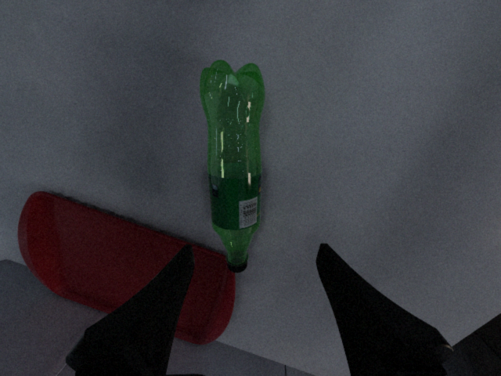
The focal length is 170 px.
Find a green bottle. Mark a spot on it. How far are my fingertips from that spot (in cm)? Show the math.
Where the fingertips would meet: at (255, 255), depth ~ 13.8 cm
Green bottle: at (234, 118), depth ~ 14.8 cm
Forward = object depth - fingertip depth = 14.8 - 13.8 = 1.0 cm
Right of the fingertips ~ -1.8 cm
Down from the fingertips ~ -11.5 cm
Straight-line distance = sqrt(forward**2 + right**2 + down**2) = sqrt(1.0**2 + (-1.8)**2 + (-11.5)**2) = 11.7 cm
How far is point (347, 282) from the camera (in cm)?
9.7
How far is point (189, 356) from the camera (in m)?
0.345
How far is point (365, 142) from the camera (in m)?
0.195
